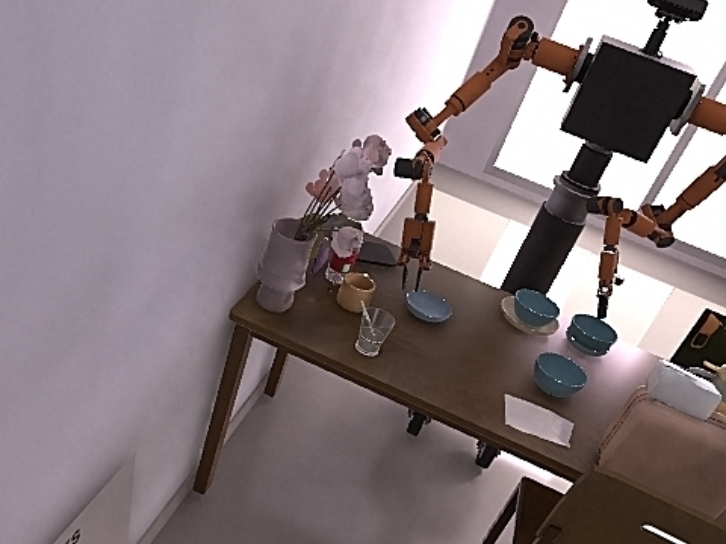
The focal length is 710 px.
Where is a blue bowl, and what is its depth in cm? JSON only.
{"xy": [560, 369], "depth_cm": 195.5}
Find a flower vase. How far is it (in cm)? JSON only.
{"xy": [274, 292], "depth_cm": 182.0}
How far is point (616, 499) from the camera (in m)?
1.478
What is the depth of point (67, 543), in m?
1.380
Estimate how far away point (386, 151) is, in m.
1.557
